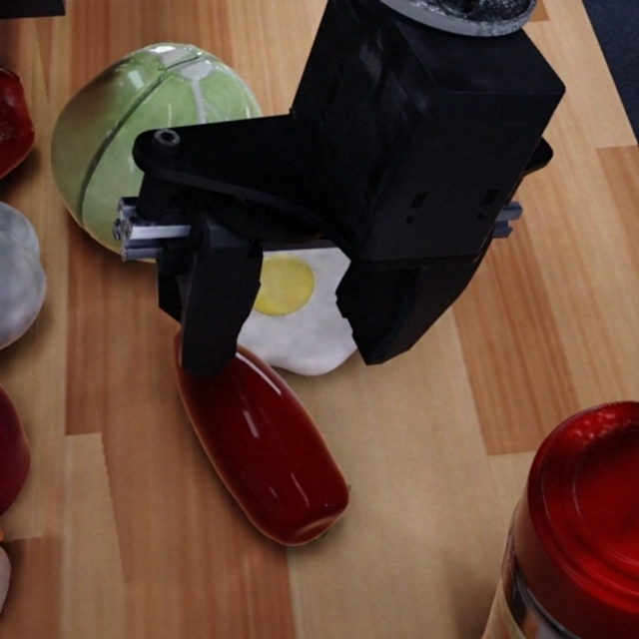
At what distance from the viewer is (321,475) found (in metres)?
0.292

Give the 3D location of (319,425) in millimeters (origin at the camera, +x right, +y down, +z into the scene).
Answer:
(0, 30, 334)

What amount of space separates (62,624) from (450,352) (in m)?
0.135

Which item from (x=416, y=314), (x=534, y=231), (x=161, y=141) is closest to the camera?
(x=161, y=141)

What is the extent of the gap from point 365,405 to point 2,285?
0.352 feet

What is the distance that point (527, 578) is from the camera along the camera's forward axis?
0.213 meters

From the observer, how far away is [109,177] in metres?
0.330

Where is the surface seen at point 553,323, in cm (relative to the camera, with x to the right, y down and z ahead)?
(7.1, 0.1, 35.6)

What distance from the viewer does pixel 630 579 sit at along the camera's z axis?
0.638 feet

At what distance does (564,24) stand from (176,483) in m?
0.237

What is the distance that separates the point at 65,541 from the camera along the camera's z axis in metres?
0.312

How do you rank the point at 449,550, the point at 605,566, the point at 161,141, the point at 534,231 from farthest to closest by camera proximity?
the point at 534,231
the point at 449,550
the point at 161,141
the point at 605,566

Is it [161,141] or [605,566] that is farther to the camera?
[161,141]

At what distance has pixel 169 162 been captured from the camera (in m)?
0.230

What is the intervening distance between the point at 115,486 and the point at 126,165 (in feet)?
0.293

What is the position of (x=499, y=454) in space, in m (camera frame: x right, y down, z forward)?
(0.051, 0.038, 0.328)

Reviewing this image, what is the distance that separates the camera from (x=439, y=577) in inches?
12.03

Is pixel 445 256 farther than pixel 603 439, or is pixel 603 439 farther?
pixel 445 256

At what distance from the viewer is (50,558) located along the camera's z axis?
1.013ft

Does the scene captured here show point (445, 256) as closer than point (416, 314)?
Yes

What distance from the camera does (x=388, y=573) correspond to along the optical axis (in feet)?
1.004

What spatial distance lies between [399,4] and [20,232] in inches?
6.65

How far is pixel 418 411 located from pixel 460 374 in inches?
0.72
